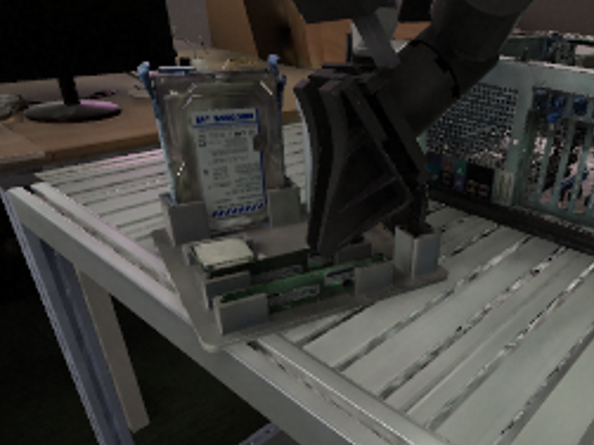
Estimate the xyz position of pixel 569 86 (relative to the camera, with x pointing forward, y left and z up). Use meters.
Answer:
(0.443, -0.268, 0.132)

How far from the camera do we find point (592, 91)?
426 millimetres

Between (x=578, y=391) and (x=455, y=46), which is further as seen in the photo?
(x=455, y=46)

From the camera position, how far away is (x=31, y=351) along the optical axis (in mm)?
1746

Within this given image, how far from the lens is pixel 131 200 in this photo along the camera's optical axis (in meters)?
0.632

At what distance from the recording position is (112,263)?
0.492m

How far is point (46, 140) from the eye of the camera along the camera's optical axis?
1129 millimetres

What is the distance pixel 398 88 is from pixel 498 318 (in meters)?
0.195

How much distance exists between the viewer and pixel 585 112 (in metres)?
0.440

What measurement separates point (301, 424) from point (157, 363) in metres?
1.420

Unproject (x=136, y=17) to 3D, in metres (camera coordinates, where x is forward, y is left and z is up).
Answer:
(1.343, 0.338, 0.466)

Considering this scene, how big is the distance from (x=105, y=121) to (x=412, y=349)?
1.087 meters

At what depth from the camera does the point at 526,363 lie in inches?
12.50

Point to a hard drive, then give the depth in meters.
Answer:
(216, 140), 0.485 meters

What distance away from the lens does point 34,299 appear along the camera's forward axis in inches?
80.08

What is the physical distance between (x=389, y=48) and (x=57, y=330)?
642mm
